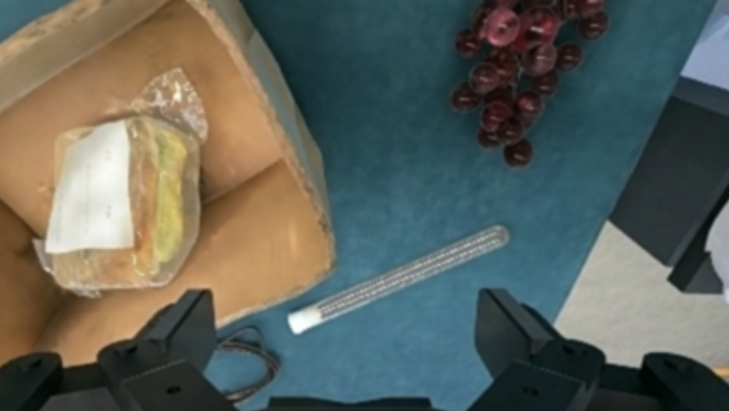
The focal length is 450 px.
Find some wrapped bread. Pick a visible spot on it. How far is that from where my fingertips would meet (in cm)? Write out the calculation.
Where the fingertips would meet: pixel (344, 309), depth ~ 15.3 cm
Wrapped bread: pixel (117, 215), depth ~ 25.9 cm
Ahead = object depth - fingertip depth = 25.9 - 15.3 = 10.6 cm
Right of the fingertips ~ -12.6 cm
Down from the fingertips ~ -4.1 cm
Total distance = sqrt(ahead**2 + right**2 + down**2) = sqrt(10.6**2 + (-12.6)**2 + (-4.1)**2) = 17.0 cm
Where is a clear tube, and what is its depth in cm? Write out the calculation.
Location: (468, 247)
Edge pixels: (305, 318), (508, 231)
Apparent span = sqrt((508 - 305)**2 + (318 - 231)**2) = 221 px
Physical span ~ 19.0 cm
Distance from the camera = focal length * physical span / apparent span = 450 * 19.0 / 221 = 38.7 cm
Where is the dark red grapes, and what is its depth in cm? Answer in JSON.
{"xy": [502, 65], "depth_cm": 29.2}
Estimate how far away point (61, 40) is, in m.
0.166
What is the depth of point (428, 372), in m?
0.494
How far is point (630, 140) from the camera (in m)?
0.362
